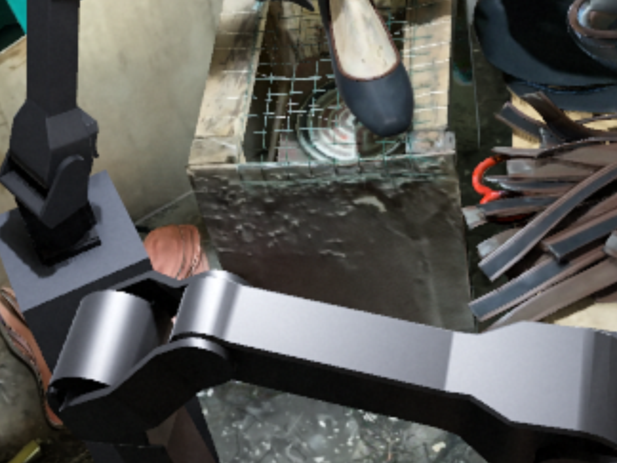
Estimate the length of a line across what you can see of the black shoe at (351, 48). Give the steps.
True span: about 7.1 cm
Edges: (331, 58), (390, 32)
Span in the image = sqrt((390 - 331)^2 + (58 - 32)^2) = 64 px
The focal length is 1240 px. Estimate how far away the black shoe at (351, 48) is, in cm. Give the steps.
Distance from the camera = focal length * true span / span in the image = 1240 * 7.1 / 64 = 137.6 cm
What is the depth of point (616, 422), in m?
0.579
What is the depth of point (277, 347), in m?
0.621
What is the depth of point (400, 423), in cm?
165.4
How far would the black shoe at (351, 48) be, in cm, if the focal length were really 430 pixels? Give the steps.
Distance from the camera = focal length * true span / span in the image = 430 * 7.1 / 64 = 47.7 cm
